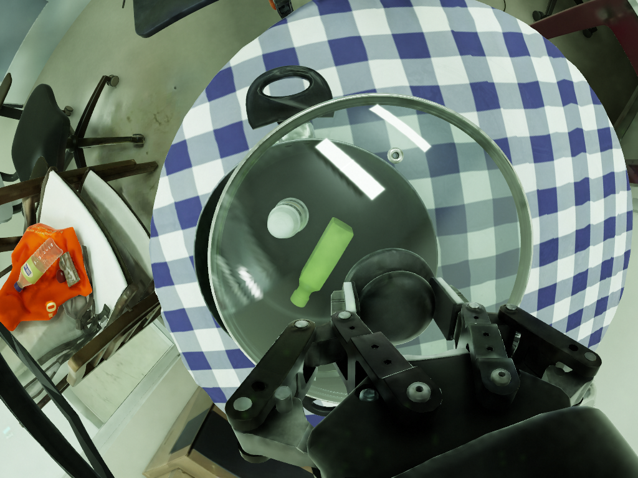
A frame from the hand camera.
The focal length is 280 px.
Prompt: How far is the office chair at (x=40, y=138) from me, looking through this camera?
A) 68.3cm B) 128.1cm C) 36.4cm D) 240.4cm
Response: A

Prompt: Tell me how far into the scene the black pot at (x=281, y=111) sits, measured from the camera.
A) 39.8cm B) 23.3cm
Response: B

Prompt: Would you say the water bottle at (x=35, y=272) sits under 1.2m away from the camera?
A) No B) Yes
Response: B

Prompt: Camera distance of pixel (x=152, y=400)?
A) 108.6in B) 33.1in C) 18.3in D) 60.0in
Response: B

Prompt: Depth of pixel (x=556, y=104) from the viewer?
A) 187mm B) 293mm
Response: B

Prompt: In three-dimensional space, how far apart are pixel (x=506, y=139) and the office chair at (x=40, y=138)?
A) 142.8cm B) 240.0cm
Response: A

